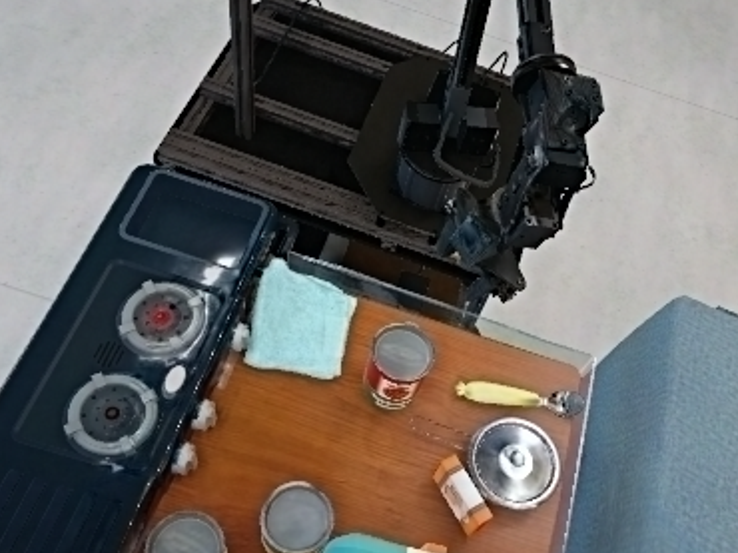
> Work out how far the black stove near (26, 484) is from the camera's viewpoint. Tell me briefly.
Its depth is about 695 mm.
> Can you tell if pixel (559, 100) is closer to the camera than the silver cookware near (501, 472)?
yes
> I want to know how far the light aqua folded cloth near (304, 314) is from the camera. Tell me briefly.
Its depth is about 855 mm.
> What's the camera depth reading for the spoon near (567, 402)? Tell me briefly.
Close to 841 mm.
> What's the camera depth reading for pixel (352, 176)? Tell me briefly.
Roughly 1034 mm from the viewpoint.
